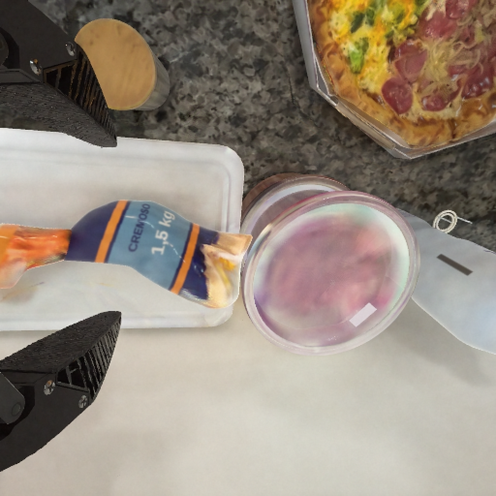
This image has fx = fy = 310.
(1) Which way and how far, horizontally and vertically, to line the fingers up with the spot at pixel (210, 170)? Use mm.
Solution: Right by 41 mm, up by 49 mm.
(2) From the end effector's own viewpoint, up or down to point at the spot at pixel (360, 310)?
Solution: Down.
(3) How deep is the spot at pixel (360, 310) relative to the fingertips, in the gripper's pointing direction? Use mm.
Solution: Roughly 99 mm.
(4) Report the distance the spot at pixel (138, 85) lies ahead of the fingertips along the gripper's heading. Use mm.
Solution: Roughly 25 mm.
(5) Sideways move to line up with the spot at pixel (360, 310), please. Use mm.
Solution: Right by 174 mm.
